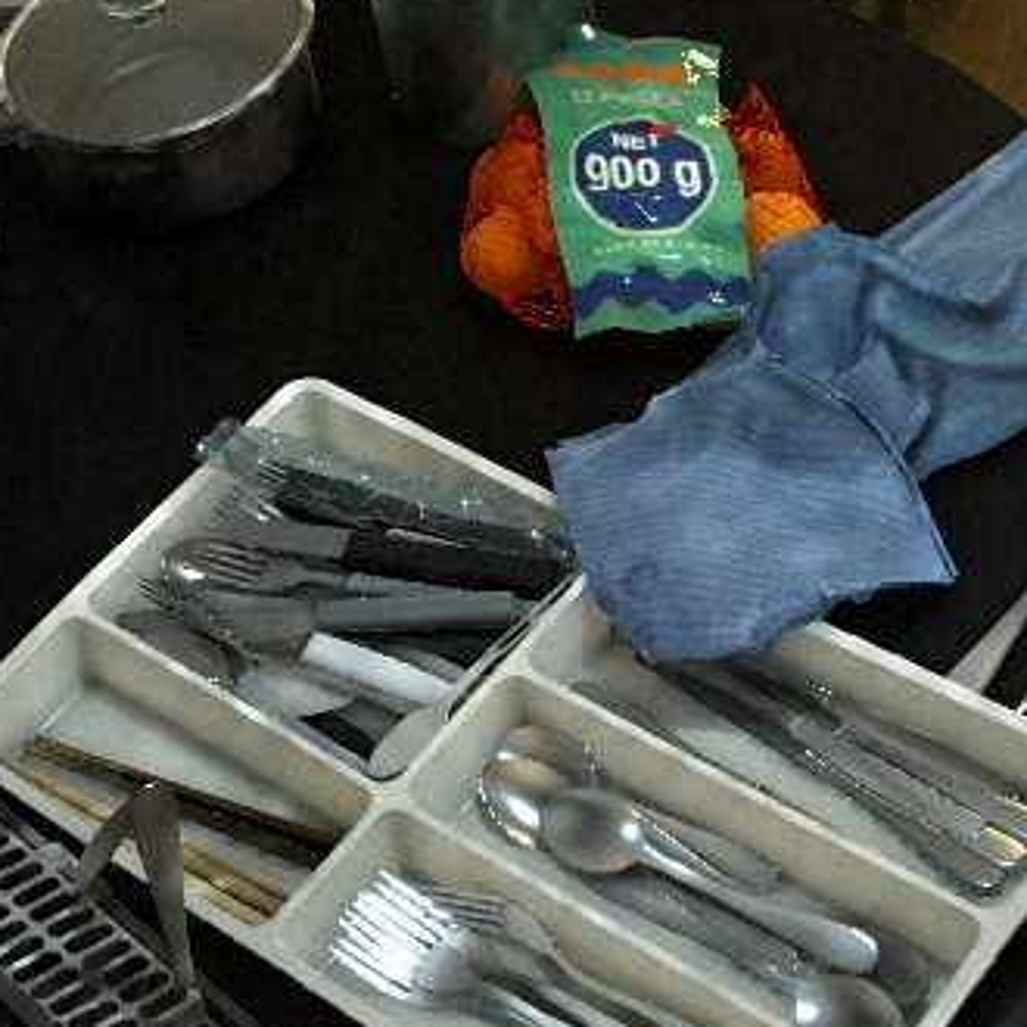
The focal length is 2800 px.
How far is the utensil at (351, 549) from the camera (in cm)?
152.8
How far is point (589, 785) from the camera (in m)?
1.341
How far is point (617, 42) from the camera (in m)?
1.671
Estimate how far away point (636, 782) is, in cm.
133.5
